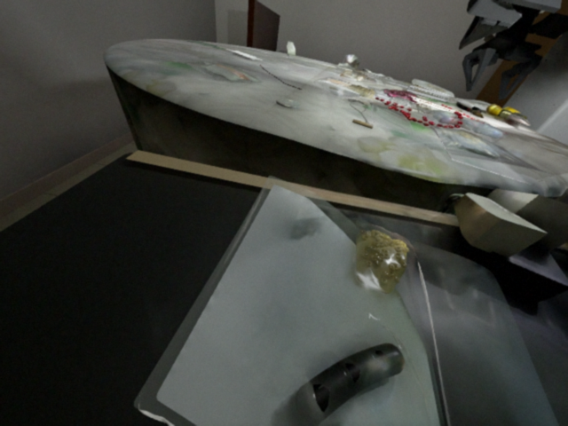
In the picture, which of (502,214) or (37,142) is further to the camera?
(37,142)

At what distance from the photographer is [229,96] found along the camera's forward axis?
223 millimetres

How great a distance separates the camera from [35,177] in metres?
1.008

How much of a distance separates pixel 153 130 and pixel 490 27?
1.660 feet

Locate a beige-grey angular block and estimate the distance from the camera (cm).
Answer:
(500, 230), 9.5 cm

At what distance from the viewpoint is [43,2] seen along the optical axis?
0.910 m

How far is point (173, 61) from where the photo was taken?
1.015 ft

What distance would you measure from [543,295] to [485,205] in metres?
0.049

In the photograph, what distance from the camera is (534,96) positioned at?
502 mm

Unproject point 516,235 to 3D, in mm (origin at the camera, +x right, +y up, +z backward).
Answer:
(108, -10, -93)

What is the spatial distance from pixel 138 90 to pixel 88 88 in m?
1.501

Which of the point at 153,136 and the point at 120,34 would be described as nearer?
the point at 153,136

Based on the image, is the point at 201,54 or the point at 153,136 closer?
the point at 153,136

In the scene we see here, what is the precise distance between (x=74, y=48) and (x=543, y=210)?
1796mm

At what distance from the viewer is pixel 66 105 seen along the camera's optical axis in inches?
42.53

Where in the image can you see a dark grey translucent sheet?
[493, 353]

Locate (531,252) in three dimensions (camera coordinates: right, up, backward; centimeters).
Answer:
(13.1, -2.1, -10.7)

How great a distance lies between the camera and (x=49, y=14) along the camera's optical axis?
0.940 metres

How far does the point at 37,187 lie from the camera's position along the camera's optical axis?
1.018 m
